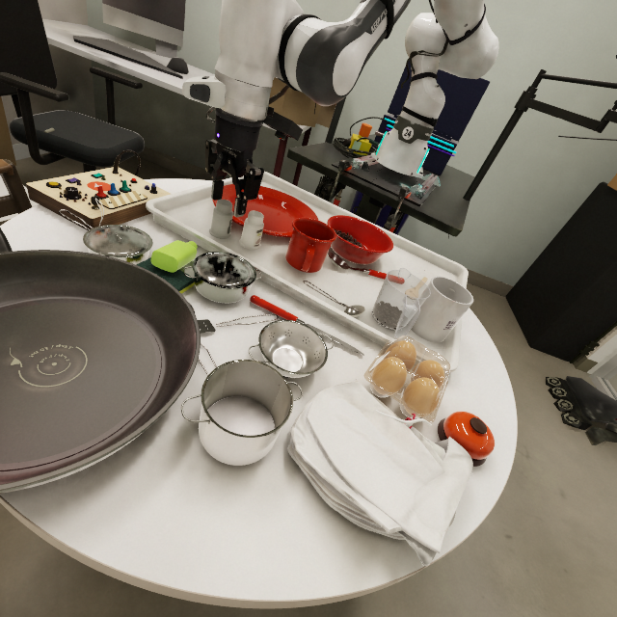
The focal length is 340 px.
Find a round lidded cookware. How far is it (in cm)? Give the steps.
Position in the image: (222, 263)
Endpoints: (194, 269), (253, 269)
Apparent size = 253 - 194 = 59 px
Real size ~ 9.6 cm
Depth = focal length * real size / apparent size = 340 * 9.6 / 59 = 55.3 cm
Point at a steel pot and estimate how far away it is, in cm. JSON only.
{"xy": [236, 414], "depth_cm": 40.6}
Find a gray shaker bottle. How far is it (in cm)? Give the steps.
Position in the image: (221, 209)
Endpoints: (219, 238), (223, 199)
Apparent size = sqrt((223 - 219)**2 + (238 - 199)**2) = 39 px
Real size ~ 7.5 cm
Depth = focal length * real size / apparent size = 340 * 7.5 / 39 = 65.4 cm
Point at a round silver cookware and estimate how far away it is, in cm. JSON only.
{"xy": [122, 240], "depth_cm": 54.9}
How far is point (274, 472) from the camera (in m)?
0.366
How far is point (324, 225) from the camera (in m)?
0.696
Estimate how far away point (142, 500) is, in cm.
31.2
